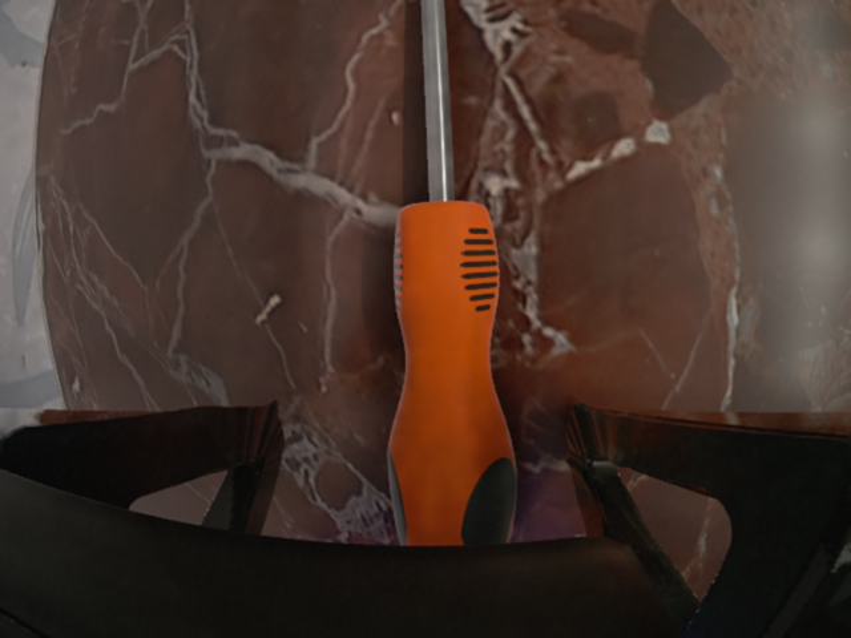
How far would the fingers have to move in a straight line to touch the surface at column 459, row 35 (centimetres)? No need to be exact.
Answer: I estimate 10cm.
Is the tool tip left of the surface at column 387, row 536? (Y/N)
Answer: N
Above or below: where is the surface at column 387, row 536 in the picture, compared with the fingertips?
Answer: In the picture, the surface at column 387, row 536 is below the fingertips.
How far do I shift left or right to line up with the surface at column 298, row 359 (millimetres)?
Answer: My estimate is 36mm to the left.
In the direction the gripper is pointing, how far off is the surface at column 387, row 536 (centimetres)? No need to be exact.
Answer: That'd be 2cm.
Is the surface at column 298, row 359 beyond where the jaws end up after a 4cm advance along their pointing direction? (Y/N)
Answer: N
